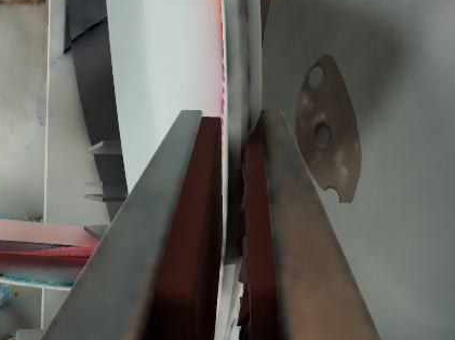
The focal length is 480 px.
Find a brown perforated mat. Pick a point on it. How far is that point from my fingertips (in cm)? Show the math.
Where the fingertips would meet: at (231, 176), depth ≈ 7.9 cm
Brown perforated mat: at (339, 149), depth ≈ 19.5 cm
Forward = object depth - fingertip depth = 19.5 - 7.9 = 11.6 cm
Right of the fingertips ≈ 4.4 cm
Down from the fingertips ≈ 0.1 cm
Straight-line distance = √(forward² + right² + down²) = √(11.6² + 4.4² + 0.1²) = 12.4 cm
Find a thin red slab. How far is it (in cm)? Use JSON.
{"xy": [38, 233], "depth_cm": 31.1}
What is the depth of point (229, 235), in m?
0.069
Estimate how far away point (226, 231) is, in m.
0.069
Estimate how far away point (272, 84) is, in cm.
23.1
